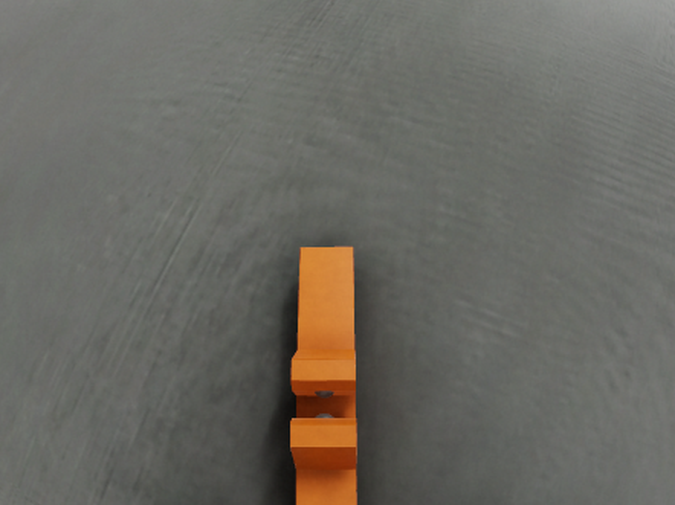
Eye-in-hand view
Of point column 515, row 331 and point column 341, row 188, the one nearer the lens is point column 515, row 331.
The 3D distance between point column 486, row 452 and point column 341, row 188 comes to 10 cm.
Point column 579, row 48 is more remote from the camera than point column 486, row 452 by 8 cm.
From where the picture was taken, point column 220, row 261 is about 16 cm away.
The distance from the camera to point column 275, row 240 is 16 cm.
